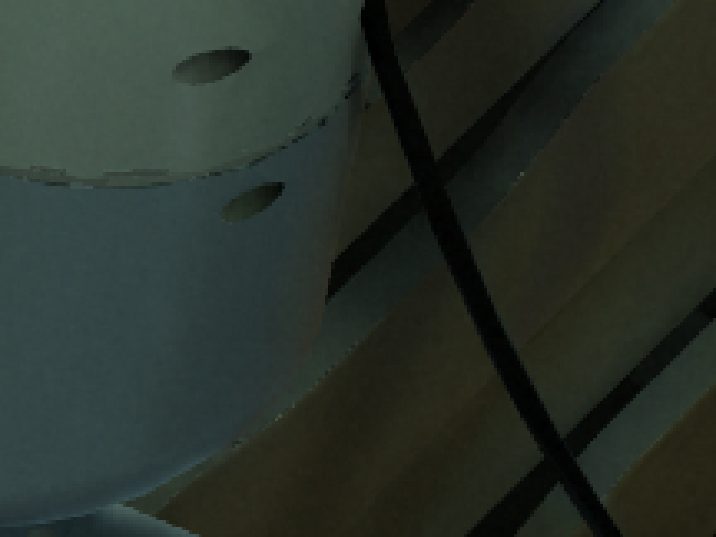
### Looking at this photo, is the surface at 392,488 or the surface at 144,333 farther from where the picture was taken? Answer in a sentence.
Measured from the camera, the farther of the surface at 392,488 and the surface at 144,333 is the surface at 392,488.

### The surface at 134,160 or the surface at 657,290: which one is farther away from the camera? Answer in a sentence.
Out of the surface at 134,160 and the surface at 657,290, the one further from the camera is the surface at 657,290.

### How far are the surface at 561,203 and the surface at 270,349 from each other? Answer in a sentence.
Between the surface at 561,203 and the surface at 270,349, the distance is 0.97 m.

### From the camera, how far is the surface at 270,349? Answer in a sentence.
In camera coordinates, the surface at 270,349 has a depth of 1.42 m.

